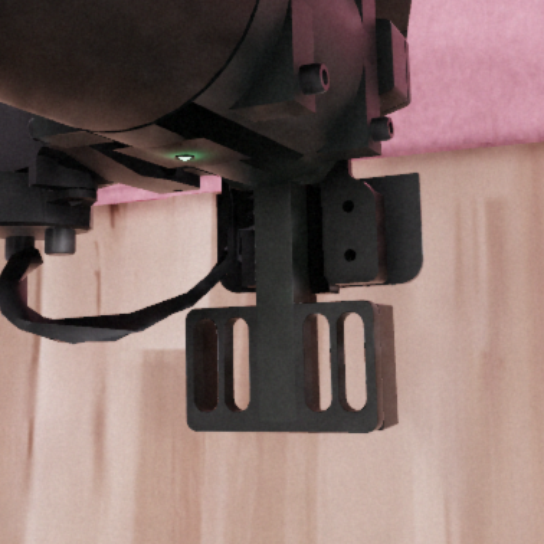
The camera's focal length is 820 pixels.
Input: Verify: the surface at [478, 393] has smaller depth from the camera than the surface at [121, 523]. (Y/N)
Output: Y.
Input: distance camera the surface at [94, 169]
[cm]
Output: Approximately 18.8 centimeters.
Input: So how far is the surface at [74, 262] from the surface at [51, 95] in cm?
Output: Approximately 26.8 centimeters.
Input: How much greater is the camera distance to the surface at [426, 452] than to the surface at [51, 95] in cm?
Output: Approximately 18.1 centimeters.
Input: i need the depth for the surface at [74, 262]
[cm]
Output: Approximately 38.6 centimeters.
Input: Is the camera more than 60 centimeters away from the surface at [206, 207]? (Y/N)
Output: N.
